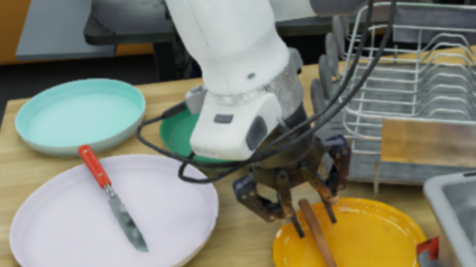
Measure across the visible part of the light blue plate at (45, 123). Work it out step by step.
Actual size ~ 18.3 cm
Edges: (15, 128), (144, 107)
Size in pixels = sqrt((144 - 15)**2 + (128 - 107)**2) = 131 px
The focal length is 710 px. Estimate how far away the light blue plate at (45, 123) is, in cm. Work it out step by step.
Distance from the camera = focal length * actual size / size in pixels = 710 * 18.3 / 131 = 99.2 cm
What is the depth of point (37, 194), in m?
0.890
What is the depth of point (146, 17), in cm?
122.0
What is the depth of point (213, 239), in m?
0.845
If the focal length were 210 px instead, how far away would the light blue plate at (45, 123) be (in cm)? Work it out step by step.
Distance from the camera = focal length * actual size / size in pixels = 210 * 18.3 / 131 = 29.3 cm
